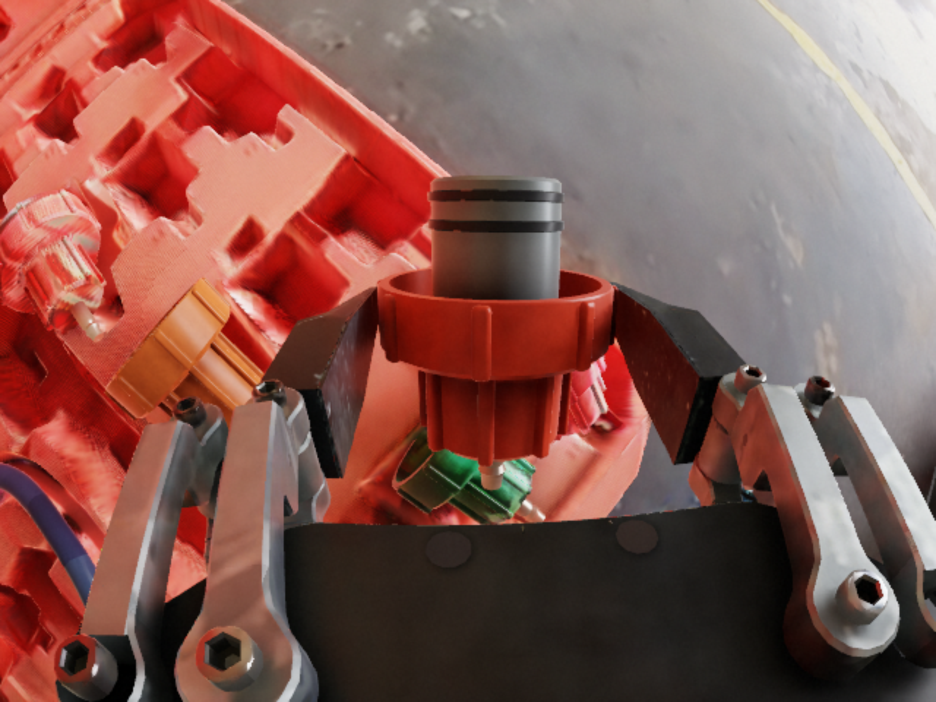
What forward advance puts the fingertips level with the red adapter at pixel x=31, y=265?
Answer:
36 mm
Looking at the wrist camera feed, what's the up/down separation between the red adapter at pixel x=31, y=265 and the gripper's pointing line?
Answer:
8 mm up
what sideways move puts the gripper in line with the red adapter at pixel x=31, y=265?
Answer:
214 mm to the left
